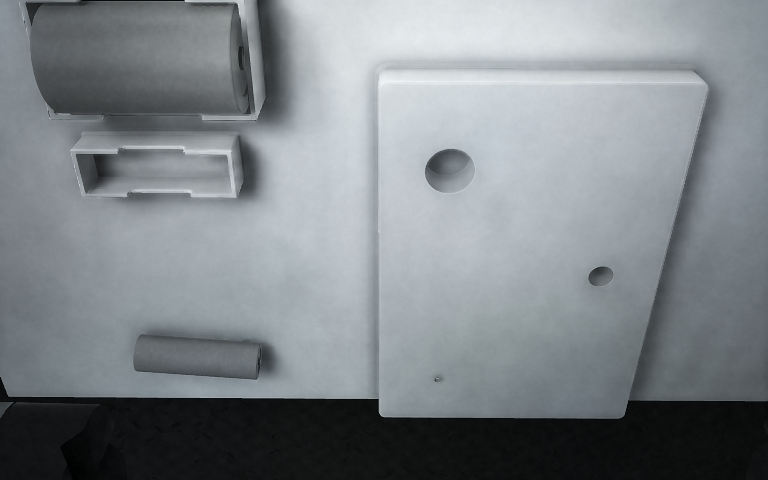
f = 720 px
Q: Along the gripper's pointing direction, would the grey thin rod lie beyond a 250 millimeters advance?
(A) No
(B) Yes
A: (A) No
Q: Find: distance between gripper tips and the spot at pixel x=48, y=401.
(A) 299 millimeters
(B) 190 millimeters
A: (A) 299 millimeters
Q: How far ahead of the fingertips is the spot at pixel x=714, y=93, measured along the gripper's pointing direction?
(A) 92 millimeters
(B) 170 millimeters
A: (B) 170 millimeters
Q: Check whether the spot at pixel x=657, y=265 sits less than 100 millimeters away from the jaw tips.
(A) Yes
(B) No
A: (B) No
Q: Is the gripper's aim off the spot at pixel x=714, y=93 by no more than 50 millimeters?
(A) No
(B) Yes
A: (A) No
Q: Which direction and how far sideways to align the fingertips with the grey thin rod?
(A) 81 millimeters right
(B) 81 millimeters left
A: (B) 81 millimeters left
